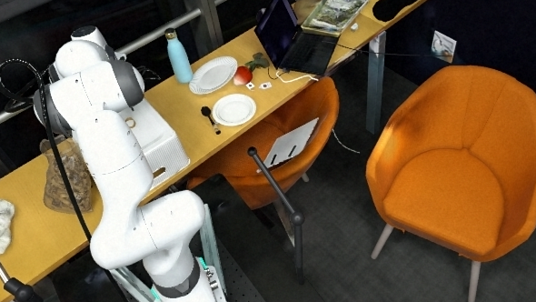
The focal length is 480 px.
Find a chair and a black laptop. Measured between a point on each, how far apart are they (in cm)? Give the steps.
Chair: pixel (489, 155), depth ≈ 204.9 cm
Black laptop: pixel (294, 55), depth ≈ 212.5 cm
Offset in the image plane ≈ 93.6 cm
Depth offset = 212.5 - 204.9 = 7.6 cm
Distance = √(offset in the image plane² + depth offset²) = √(93.6² + 7.6²) = 93.9 cm
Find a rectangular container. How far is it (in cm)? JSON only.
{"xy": [322, 18], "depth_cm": 226.1}
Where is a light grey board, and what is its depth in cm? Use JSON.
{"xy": [288, 142], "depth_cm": 203.7}
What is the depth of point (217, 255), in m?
1.43
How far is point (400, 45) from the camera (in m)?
2.95
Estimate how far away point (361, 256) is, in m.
2.28
